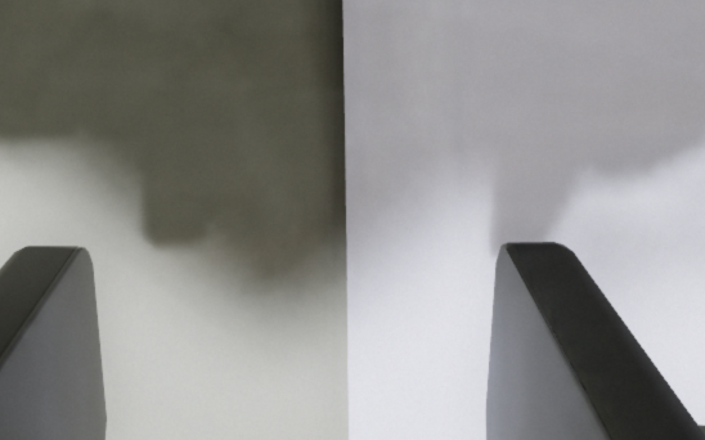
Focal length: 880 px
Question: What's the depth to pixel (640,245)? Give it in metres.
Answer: 0.107 m

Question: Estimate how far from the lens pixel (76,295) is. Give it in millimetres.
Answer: 73 mm

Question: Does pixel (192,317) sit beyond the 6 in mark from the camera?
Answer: nope

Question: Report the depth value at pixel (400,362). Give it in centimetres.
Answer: 11.1 cm

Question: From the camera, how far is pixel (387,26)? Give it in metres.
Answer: 0.096 m

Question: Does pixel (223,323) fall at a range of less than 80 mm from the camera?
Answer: nope

